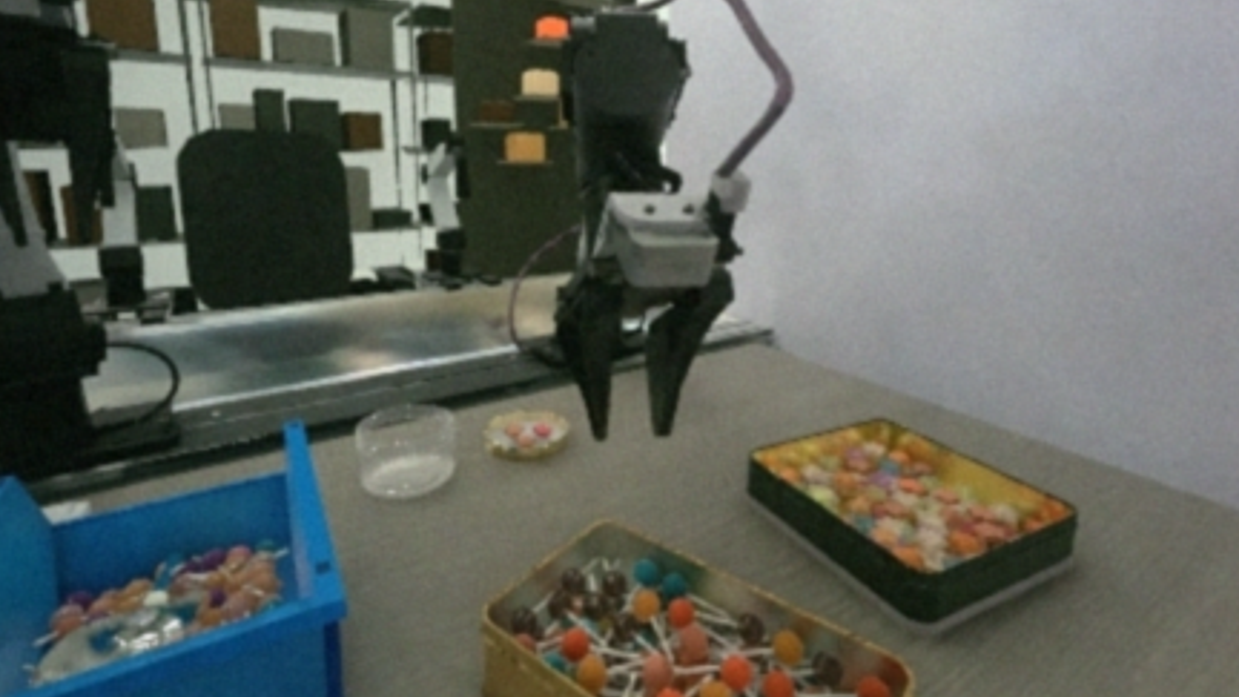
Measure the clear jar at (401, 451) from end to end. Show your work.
Actual size ≈ 7.7 cm
Opposite edges: (358, 455), (452, 447)
Size in the image = sqrt((452 - 358)^2 + (455 - 447)^2) = 94 px
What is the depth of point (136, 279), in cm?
108.4
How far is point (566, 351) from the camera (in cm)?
40.5
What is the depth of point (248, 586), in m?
0.375
